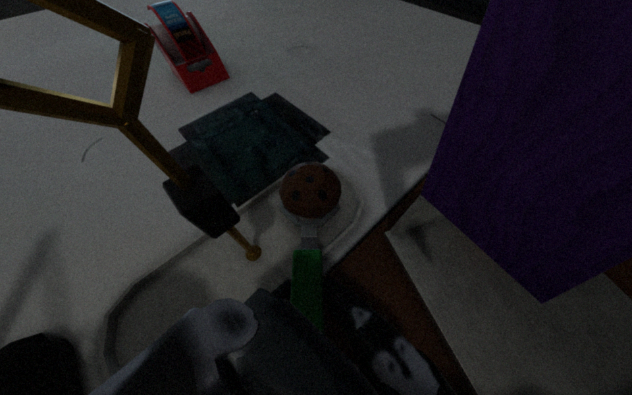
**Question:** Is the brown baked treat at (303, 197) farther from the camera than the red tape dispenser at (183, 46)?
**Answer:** No

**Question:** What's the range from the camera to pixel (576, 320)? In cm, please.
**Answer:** 13.8 cm

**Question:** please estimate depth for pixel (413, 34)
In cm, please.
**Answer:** 35.5 cm

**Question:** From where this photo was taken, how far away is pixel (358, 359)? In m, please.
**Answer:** 0.085 m

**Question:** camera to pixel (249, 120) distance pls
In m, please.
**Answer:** 0.243 m

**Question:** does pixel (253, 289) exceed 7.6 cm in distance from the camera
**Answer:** Yes

